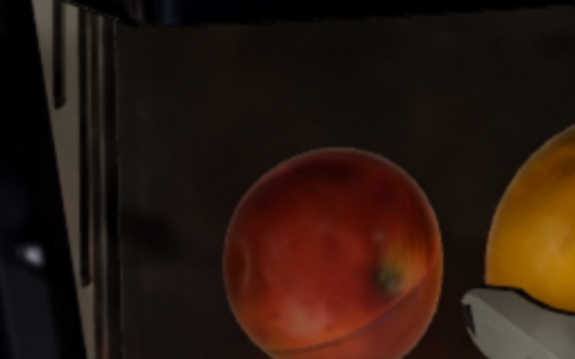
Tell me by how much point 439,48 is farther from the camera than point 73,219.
18.5 centimeters
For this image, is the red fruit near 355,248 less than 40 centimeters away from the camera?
No
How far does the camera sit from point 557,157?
79.0 centimeters
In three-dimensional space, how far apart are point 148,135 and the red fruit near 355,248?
14.5 centimeters
